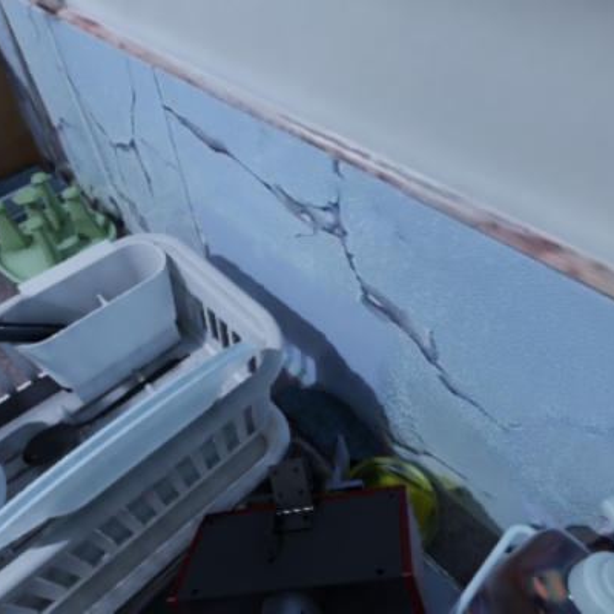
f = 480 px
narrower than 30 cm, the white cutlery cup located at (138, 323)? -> yes
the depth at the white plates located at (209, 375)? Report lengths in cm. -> Depth: 28.3 cm.
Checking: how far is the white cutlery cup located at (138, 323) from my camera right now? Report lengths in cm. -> Roughly 45.6 cm.
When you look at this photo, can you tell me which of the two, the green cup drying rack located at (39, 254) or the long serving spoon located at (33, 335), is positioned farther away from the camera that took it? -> The green cup drying rack, it's more distant.
